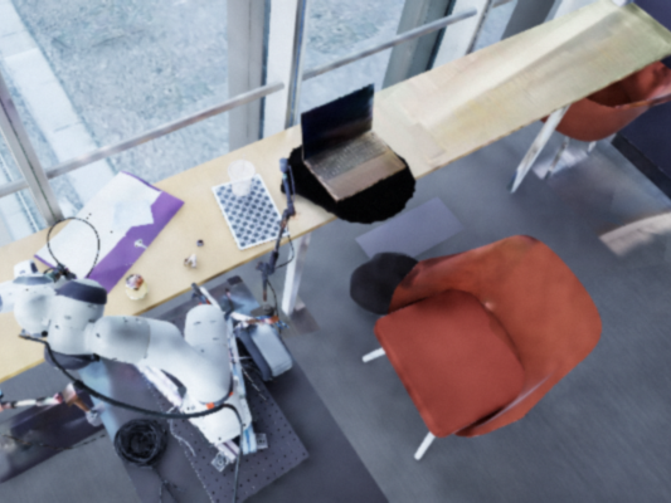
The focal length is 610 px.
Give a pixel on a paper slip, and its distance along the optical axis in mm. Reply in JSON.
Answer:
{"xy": [117, 211], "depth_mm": 2170}

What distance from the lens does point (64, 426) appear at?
247.0cm

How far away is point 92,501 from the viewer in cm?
234.6

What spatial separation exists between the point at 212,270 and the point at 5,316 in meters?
0.676

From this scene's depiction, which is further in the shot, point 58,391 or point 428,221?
point 428,221

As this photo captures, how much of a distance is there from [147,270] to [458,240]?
1735 millimetres

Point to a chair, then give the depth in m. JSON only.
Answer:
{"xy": [523, 316], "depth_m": 2.392}

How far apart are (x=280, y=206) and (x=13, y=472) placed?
1.491 meters

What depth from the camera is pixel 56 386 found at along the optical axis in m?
2.550

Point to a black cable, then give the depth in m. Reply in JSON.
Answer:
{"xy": [132, 455], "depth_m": 1.727}

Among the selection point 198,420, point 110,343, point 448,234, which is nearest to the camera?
point 110,343

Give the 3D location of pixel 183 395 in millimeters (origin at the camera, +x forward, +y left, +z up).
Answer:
(1811, 458, -433)

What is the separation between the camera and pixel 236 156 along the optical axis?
238.6 centimetres

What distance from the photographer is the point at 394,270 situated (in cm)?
285.1

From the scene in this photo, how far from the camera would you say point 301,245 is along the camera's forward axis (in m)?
2.338

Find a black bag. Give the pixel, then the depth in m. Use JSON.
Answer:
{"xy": [403, 185], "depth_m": 2.382}

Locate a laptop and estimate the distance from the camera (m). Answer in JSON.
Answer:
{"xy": [340, 159], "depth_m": 2.386}

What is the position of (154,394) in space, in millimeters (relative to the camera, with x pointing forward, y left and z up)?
(1849, 557, -439)

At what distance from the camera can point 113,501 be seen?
7.731 ft

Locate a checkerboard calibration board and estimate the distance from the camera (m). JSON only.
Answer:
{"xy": [257, 223], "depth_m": 2.228}

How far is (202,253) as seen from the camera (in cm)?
214.2

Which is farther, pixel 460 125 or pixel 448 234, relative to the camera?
pixel 448 234

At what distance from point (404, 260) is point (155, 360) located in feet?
5.529
